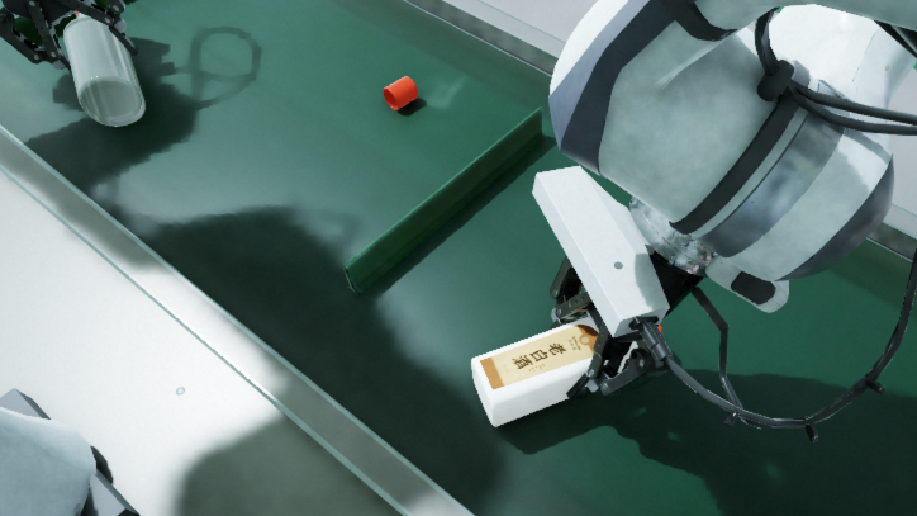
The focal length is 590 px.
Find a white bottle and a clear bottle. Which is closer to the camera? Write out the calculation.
White bottle: pixel (550, 367), depth ≈ 52.0 cm
Clear bottle: pixel (103, 64), depth ≈ 70.2 cm
Depths: 52.0 < 70.2
Closer to the camera: white bottle
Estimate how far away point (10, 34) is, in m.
0.705
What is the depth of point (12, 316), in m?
0.590
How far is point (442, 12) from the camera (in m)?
0.869
